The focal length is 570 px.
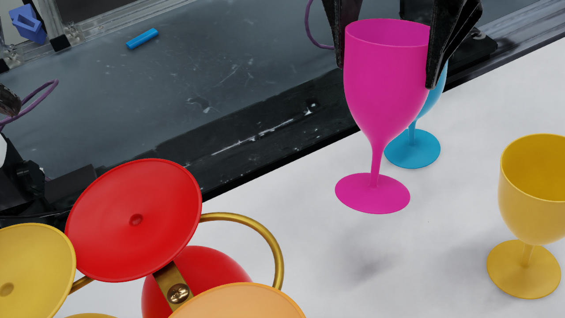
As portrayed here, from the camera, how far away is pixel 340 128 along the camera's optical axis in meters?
0.82

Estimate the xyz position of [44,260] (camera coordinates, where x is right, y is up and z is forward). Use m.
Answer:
(-0.121, -0.052, 0.289)

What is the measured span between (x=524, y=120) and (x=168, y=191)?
607 millimetres

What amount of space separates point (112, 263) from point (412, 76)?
292 millimetres

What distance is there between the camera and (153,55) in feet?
3.36

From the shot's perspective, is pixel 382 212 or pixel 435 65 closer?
pixel 435 65

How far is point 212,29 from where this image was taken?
1053 millimetres

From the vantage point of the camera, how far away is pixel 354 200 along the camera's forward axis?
549 mm

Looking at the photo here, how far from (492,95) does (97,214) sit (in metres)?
0.66

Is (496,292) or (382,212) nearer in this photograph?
(382,212)

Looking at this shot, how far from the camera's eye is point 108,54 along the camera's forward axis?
1050 millimetres

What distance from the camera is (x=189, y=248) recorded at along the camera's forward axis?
36.2 centimetres

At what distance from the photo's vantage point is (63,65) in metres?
1.05

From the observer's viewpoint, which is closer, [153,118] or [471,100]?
[471,100]

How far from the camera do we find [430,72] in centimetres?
46.7

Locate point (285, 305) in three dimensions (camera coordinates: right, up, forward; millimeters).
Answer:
(1, -63, 243)

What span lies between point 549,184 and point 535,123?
0.744 feet

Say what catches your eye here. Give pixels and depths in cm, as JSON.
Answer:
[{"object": "small blue bar", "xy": [152, 34], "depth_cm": 106.0}, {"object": "gold wine glass rack", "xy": [240, 217], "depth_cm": 29.3}, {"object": "pink wine glass", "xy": [369, 54], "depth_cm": 46.4}, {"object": "yellow wine glass", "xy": [532, 176], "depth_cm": 56.1}]
